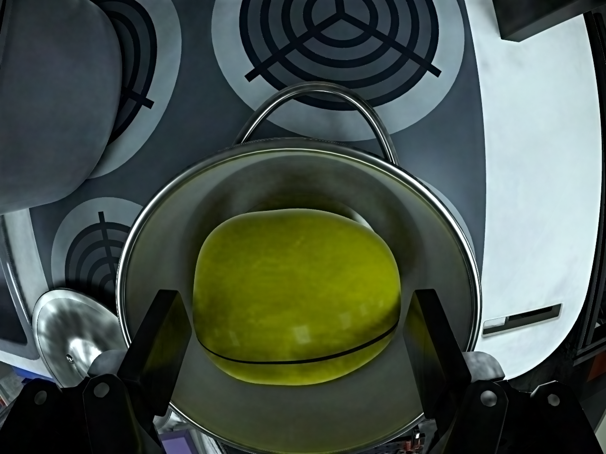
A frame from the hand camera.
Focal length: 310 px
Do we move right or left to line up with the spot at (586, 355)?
Right.
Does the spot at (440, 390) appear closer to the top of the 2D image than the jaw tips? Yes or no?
No.
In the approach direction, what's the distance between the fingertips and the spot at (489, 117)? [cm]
4.8 cm.
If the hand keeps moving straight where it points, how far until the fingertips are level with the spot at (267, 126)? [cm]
5.0 cm.
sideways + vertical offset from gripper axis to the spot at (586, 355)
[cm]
Right by 27.9 cm, down by 13.0 cm.
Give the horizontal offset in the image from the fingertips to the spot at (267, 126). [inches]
Left by 0.5 in.
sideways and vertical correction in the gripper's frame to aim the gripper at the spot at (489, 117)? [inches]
Right by 3.5 in, up by 2.4 in.
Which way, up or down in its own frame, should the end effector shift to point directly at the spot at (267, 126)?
Up.
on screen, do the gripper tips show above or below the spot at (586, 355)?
Above.
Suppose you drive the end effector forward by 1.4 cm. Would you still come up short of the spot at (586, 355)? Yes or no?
Yes.
